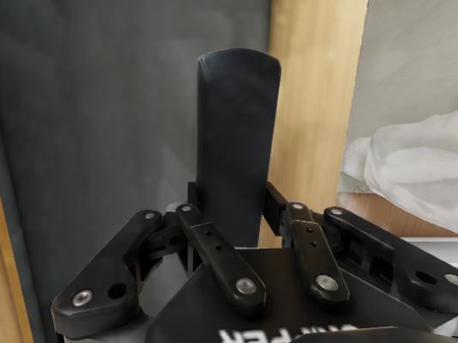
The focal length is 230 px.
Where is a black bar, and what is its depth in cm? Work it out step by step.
Pixel: (220, 132)
Edge pixels: (195, 147), (271, 148)
Span in the image = √((271 − 195)² + (148 − 147)²) = 76 px
True span ≈ 4.8 cm
Distance = focal length × true span ÷ span in the image = 230 × 4.8 ÷ 76 = 14.5 cm
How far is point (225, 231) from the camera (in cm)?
16.0
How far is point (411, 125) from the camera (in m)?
0.492
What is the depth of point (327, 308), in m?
0.065
